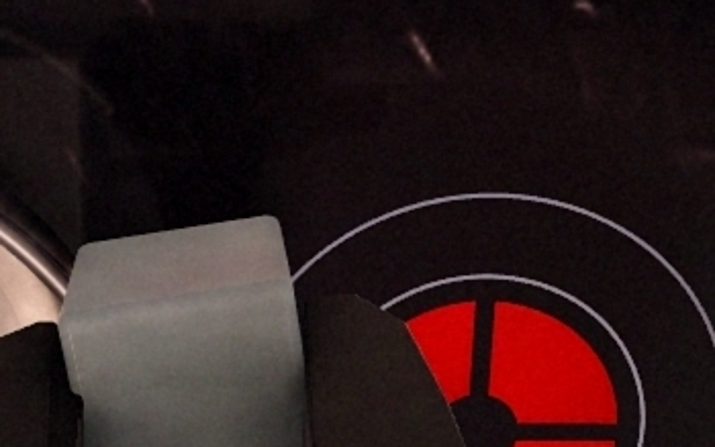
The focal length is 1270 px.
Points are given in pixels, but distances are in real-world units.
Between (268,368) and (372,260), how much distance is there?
3.80 inches

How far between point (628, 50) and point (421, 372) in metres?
0.106

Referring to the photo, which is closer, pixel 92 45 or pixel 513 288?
pixel 92 45

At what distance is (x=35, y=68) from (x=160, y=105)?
22 mm

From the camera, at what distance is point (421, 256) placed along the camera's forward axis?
0.225m

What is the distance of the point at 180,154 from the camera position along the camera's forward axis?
21.4cm

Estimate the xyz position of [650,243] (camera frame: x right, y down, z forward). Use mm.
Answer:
(50, 3, 230)

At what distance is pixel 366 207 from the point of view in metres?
0.221

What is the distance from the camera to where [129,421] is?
5.08 inches

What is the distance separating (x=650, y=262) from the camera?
23.1cm

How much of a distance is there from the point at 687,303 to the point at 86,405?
0.136 metres

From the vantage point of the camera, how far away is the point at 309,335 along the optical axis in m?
0.134

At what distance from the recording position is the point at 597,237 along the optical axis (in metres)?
0.228

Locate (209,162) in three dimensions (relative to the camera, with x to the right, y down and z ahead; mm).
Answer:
(-25, -10, 215)

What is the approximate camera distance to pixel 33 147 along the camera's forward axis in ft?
0.691

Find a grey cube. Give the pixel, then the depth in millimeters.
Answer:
(223,376), 129 millimeters
